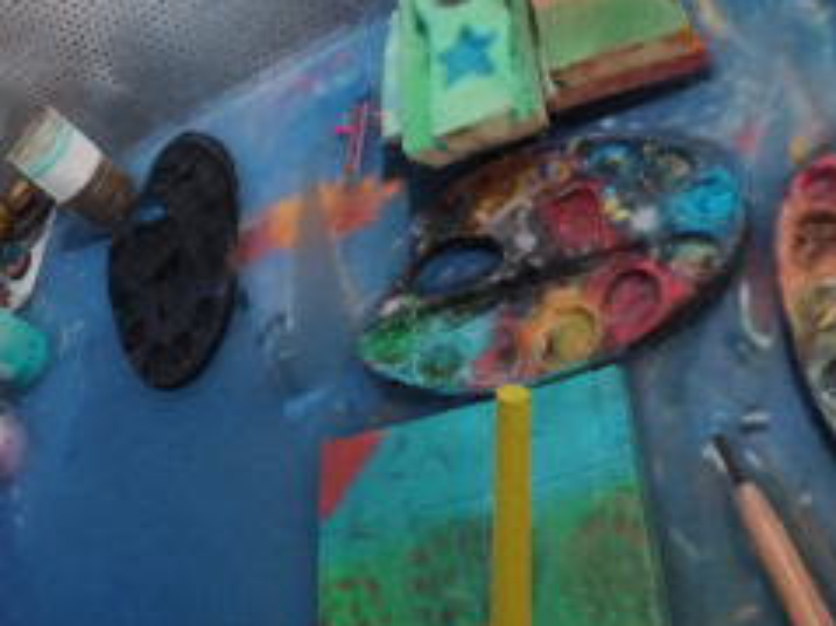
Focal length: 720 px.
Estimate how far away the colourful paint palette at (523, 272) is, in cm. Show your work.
True size ≈ 21.7 cm
Edges: (360, 338), (737, 187)
Size in the image = √((737 − 360)² + (338 − 187)²) = 406 px
Distance = focal length × true size / size in the image = 720 × 21.7 / 406 = 38.5 cm
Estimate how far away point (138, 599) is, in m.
0.370
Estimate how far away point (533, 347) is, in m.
0.345
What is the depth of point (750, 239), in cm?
33.7
